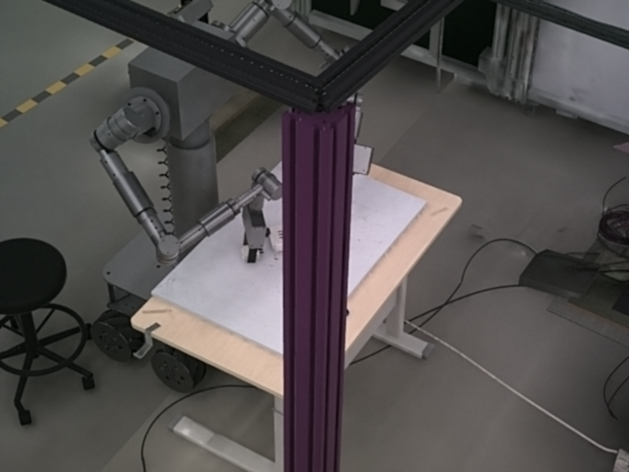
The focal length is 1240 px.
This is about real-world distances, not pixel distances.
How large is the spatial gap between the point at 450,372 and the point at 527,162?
1215 mm

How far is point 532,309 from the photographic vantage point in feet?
14.917

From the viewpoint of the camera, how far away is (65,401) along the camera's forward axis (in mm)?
4224

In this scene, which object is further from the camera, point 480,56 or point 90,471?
point 480,56

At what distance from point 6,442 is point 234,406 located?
2.498 ft

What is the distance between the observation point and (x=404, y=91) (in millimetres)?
5520

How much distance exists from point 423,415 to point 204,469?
758 mm

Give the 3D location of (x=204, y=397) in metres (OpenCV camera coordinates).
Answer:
(-0.376, 0.549, 4.239)

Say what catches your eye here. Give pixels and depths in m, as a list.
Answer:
- stool (21,280): 3.940 m

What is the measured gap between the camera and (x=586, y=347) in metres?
4.413

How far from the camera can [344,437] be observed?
411.7 cm

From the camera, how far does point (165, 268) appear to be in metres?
4.272

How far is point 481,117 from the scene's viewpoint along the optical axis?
538.3 centimetres

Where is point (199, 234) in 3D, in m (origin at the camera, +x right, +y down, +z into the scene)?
(-0.323, -0.003, 3.488)

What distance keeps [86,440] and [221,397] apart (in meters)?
0.474

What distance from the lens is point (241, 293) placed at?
3685 mm

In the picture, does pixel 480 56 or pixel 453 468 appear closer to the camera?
pixel 453 468
